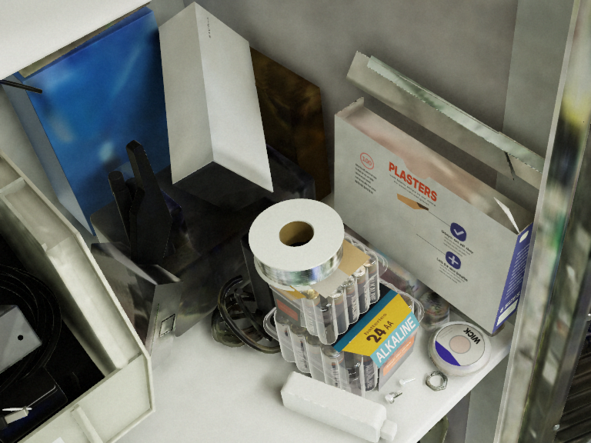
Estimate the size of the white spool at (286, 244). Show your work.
True size: about 5.8 cm
Opposite edges: (249, 244), (343, 244)
Apparent size = 343 - 249 = 94 px
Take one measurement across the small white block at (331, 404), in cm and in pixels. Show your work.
True size: about 8.0 cm
Opposite edges: (283, 385), (397, 431)
Apparent size = sqrt((397 - 283)^2 + (431 - 385)^2) = 123 px
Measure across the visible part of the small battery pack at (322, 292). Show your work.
True size: about 7.0 cm
Opposite edges: (292, 322), (368, 248)
Apparent size = sqrt((368 - 292)^2 + (322 - 248)^2) = 106 px
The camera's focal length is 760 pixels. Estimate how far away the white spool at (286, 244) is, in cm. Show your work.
Distance = focal length * true size / apparent size = 760 * 5.8 / 94 = 46.9 cm
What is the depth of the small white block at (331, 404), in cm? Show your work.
Distance = focal length * true size / apparent size = 760 * 8.0 / 123 = 49.4 cm
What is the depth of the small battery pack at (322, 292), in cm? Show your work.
Distance = focal length * true size / apparent size = 760 * 7.0 / 106 = 50.2 cm
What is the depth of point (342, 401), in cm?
49.6
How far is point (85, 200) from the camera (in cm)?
62.5
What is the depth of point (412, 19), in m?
0.451
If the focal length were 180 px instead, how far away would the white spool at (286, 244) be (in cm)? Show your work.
Distance = focal length * true size / apparent size = 180 * 5.8 / 94 = 11.1 cm
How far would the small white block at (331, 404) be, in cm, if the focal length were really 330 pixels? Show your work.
Distance = focal length * true size / apparent size = 330 * 8.0 / 123 = 21.5 cm
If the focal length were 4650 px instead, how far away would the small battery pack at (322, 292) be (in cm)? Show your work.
Distance = focal length * true size / apparent size = 4650 * 7.0 / 106 = 307.1 cm
